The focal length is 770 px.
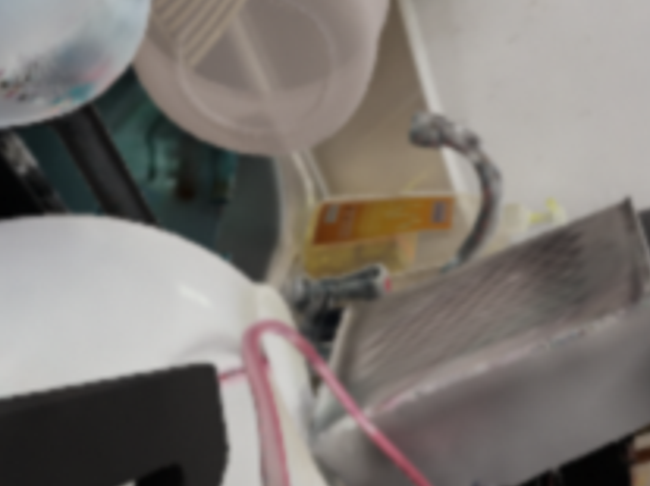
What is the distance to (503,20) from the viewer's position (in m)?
0.720

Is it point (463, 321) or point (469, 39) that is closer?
point (463, 321)

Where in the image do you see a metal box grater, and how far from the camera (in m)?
(566, 355), 0.219 m

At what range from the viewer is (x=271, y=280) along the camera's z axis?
29.86 inches

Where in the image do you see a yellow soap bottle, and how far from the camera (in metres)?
(378, 221), 0.789 metres

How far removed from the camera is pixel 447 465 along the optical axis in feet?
0.800

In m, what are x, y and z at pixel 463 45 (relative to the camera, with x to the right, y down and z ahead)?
(0.135, -0.187, 0.747)

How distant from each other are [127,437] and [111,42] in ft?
0.322

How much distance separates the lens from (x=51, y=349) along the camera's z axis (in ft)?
0.610

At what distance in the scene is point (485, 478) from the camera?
9.66 inches

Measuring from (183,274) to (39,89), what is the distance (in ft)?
0.260

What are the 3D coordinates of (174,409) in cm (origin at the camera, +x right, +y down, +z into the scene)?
(-1.6, 1.9, 8.9)

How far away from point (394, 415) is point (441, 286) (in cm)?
6.7

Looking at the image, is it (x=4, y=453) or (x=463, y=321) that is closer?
(x=4, y=453)

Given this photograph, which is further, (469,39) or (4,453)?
(469,39)

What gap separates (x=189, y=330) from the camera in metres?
0.203

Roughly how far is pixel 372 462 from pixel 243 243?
0.571 m

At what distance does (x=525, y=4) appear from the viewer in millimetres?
706

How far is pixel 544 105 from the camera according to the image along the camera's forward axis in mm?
758
